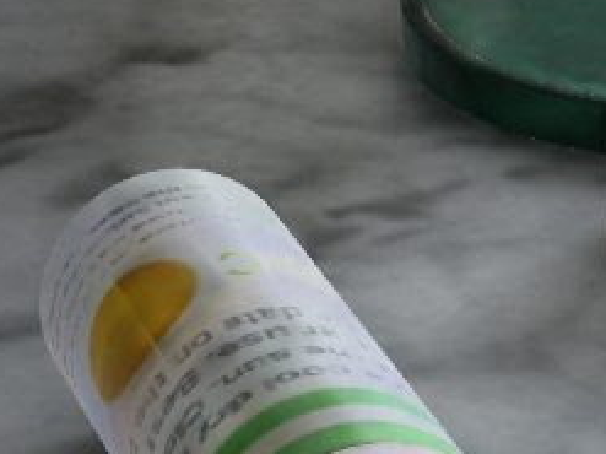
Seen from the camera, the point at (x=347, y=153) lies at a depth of 0.491 metres.
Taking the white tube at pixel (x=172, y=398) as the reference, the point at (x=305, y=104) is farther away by 0.133 metres.
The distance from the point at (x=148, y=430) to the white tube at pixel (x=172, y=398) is 0.005 metres.
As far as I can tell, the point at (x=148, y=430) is 0.375 metres from the camera.
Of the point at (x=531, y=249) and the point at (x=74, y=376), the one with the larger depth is the point at (x=531, y=249).
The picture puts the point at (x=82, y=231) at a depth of 0.409 metres.
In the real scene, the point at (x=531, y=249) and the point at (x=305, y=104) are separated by 0.053 metres, point to point.
